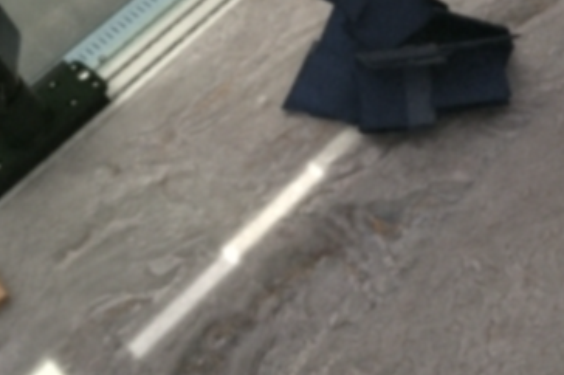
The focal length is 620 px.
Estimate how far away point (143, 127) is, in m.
0.721
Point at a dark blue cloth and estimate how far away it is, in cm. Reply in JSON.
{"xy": [380, 82], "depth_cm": 63.0}
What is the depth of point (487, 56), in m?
0.639
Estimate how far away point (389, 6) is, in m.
0.636
